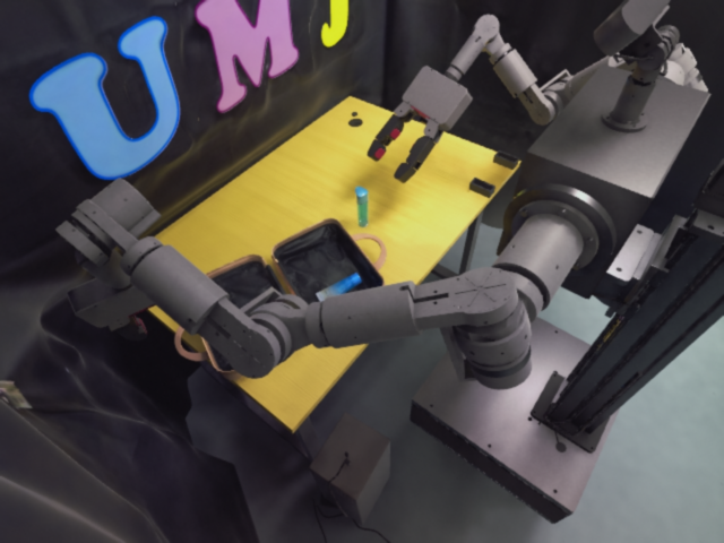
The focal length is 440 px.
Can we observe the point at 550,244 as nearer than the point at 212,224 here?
Yes

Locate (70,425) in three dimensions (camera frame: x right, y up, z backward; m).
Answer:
(-0.603, -0.320, -0.904)

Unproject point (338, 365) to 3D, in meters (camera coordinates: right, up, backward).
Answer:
(-0.058, -0.235, -1.087)

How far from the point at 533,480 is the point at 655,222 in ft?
4.38

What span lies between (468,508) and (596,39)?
148.9 cm

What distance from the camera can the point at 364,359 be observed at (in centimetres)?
190.9

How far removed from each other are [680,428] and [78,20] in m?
2.21

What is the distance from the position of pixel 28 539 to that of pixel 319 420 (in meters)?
1.53

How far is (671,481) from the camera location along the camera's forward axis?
1.56 m

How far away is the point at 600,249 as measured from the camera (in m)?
0.64

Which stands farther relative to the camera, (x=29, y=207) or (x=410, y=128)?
(x=410, y=128)

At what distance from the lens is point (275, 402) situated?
103.6cm

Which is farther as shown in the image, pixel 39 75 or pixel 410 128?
pixel 410 128

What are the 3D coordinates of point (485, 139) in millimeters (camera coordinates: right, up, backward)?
(580, 617, -2044)

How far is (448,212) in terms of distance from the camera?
4.601ft

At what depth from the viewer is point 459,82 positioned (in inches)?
74.23

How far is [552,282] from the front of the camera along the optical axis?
58.8 cm

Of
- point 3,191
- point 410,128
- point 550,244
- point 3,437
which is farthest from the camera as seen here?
point 410,128

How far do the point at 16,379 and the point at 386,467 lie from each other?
1.04 metres

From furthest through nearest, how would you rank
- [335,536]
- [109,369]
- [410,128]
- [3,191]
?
1. [410,128]
2. [335,536]
3. [109,369]
4. [3,191]

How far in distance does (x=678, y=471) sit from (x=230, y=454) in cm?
165.5

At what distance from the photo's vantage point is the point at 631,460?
160.6cm

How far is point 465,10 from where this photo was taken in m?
1.69
